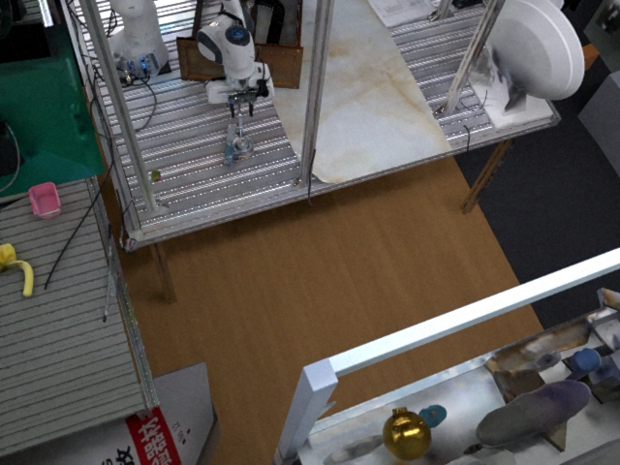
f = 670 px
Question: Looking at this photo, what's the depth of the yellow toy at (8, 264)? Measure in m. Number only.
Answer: 1.92

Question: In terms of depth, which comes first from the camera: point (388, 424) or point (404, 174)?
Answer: point (388, 424)

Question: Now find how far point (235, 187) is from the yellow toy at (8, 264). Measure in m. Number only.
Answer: 0.70

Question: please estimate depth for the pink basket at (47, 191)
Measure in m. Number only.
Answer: 2.05

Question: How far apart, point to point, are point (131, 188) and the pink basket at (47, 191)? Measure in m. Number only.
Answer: 0.25

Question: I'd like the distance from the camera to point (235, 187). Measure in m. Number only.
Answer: 2.07

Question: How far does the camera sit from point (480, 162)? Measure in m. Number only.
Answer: 3.08

